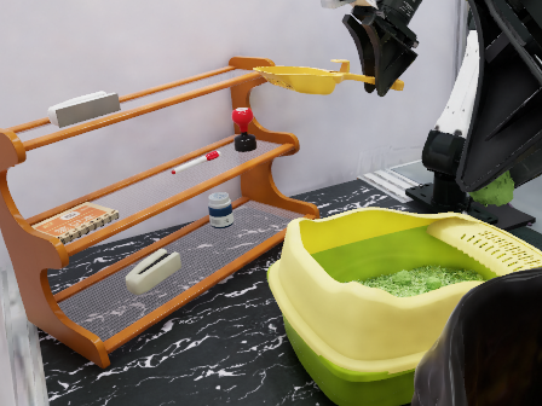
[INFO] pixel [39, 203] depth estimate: 106.0 centimetres
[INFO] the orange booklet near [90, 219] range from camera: 80.9 centimetres
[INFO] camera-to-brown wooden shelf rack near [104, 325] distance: 82.2 centimetres
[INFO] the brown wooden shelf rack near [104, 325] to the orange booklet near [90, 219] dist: 15.3 centimetres
